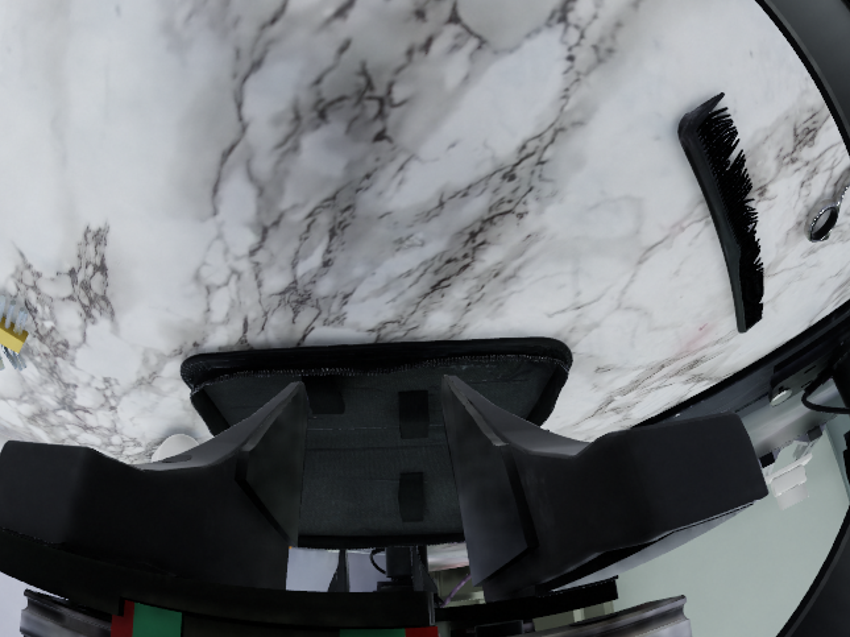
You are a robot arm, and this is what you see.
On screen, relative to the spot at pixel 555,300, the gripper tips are lower.
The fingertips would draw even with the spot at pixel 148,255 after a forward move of 0.03 metres.
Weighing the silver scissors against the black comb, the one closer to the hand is the black comb.
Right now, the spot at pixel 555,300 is 0.09 metres from the gripper tips.
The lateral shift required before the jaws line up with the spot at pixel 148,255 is 0.09 metres left.
